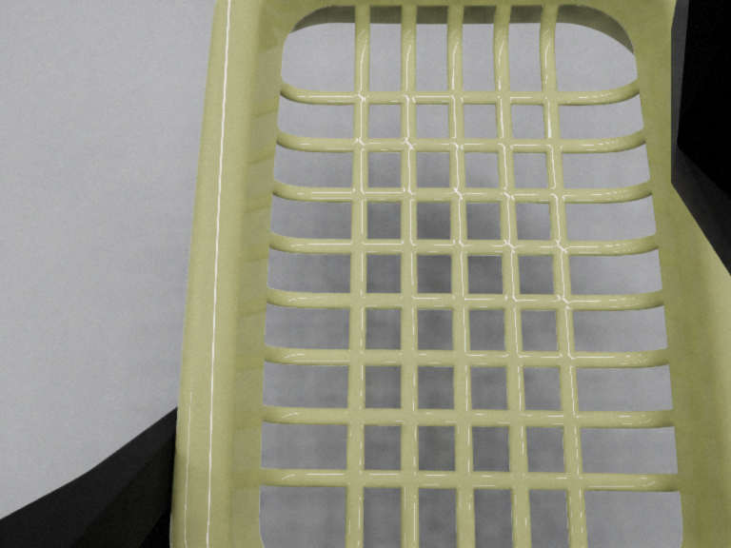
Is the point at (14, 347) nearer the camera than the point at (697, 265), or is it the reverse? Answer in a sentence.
In this photo, of the point at (14, 347) and the point at (697, 265), the one closer to the camera is the point at (697, 265).
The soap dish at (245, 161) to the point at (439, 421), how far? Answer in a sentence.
As the crow flies, the soap dish at (245, 161) to the point at (439, 421) is 5 cm.
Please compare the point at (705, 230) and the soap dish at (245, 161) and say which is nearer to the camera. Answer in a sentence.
Weighing the point at (705, 230) against the soap dish at (245, 161) for camera distance, the nearer is the point at (705, 230).
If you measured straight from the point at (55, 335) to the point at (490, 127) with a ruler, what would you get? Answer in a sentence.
The distance separating the point at (55, 335) and the point at (490, 127) is roughly 13 cm.
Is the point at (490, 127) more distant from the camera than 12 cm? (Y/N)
Y.
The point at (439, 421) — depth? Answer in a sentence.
The point at (439, 421) appears at a camera distance of 12 cm.
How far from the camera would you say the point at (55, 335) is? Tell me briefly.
The point at (55, 335) sits 20 cm from the camera.
